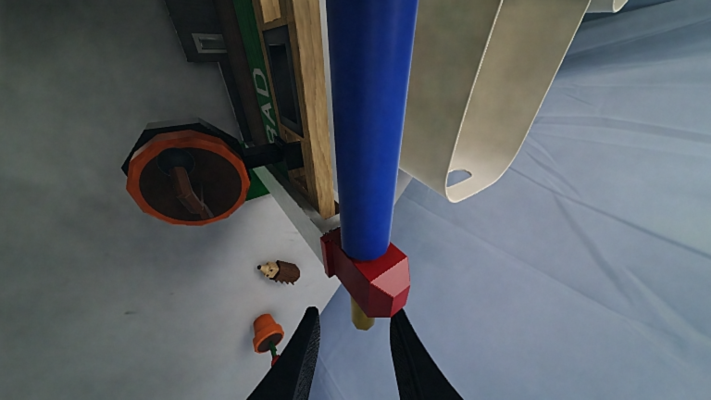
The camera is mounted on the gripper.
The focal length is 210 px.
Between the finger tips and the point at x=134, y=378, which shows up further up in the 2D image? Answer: The finger tips
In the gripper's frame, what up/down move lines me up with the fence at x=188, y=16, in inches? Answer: Up 7.1 in
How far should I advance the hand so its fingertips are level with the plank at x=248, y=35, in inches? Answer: 2.1 in
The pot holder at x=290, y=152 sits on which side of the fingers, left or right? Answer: Left
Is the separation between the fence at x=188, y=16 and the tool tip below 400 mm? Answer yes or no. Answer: Yes
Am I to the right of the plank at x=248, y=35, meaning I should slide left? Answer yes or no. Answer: Yes
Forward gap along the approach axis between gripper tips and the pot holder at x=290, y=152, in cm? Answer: 3.8 cm
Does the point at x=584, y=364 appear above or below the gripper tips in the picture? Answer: Below
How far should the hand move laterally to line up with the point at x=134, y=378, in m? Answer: Left 0.282 m
